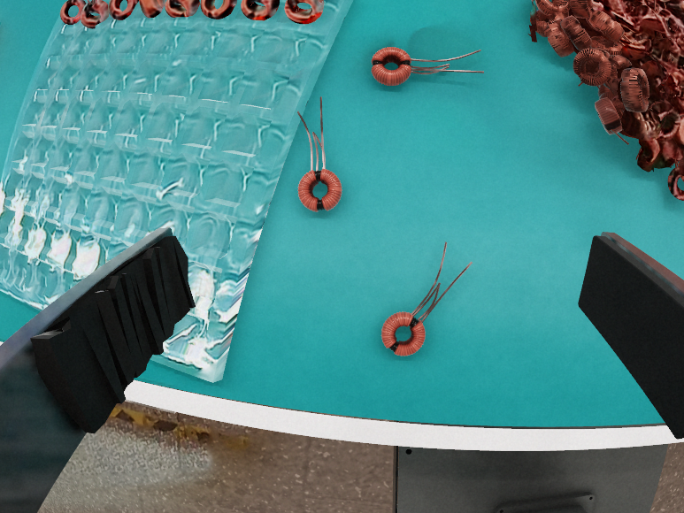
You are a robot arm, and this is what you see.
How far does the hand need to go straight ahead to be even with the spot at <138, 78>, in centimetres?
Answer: Approximately 19.5cm.
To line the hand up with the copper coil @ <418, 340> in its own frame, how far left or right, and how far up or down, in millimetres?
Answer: Right by 20mm and down by 101mm.
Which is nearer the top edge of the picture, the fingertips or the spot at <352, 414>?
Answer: The fingertips.
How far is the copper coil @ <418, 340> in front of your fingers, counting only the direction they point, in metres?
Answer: Approximately 0.120m.
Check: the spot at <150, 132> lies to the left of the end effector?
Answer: Yes.
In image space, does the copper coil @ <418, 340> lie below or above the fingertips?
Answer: Below.
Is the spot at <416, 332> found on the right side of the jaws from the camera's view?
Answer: Yes.
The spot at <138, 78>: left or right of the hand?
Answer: Left.
